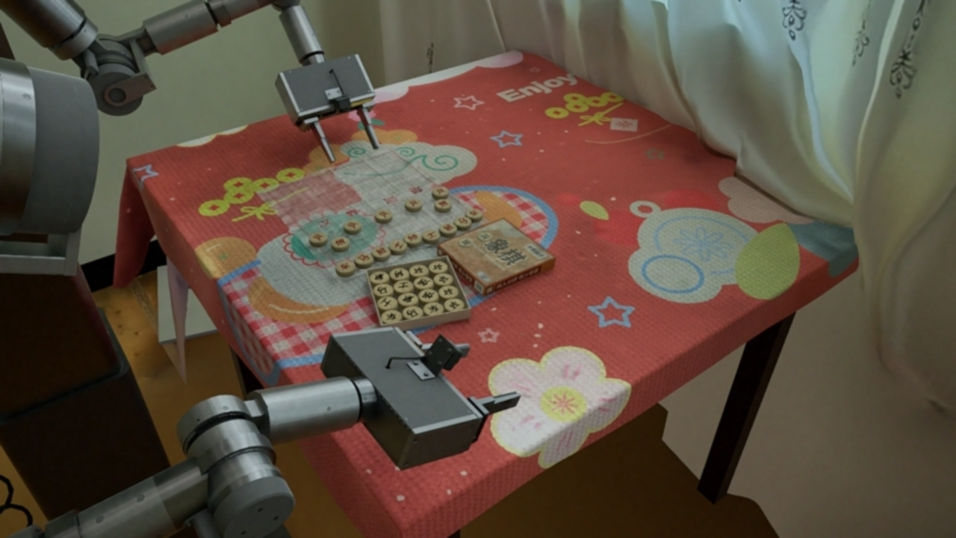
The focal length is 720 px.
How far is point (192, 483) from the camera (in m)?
0.523
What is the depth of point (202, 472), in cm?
52.7
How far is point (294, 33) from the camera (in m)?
1.261
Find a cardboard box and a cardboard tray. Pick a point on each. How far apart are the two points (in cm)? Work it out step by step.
Cardboard box: pixel (476, 252), depth ~ 106.2 cm
Cardboard tray: pixel (455, 314), depth ~ 96.7 cm
Difference in the image plane ~ 8.9 cm
Depth difference = 106.2 - 96.7 = 9.5 cm
Distance = sqrt(difference in the image plane**2 + depth difference**2) = sqrt(8.9**2 + 9.5**2) = 13.0 cm
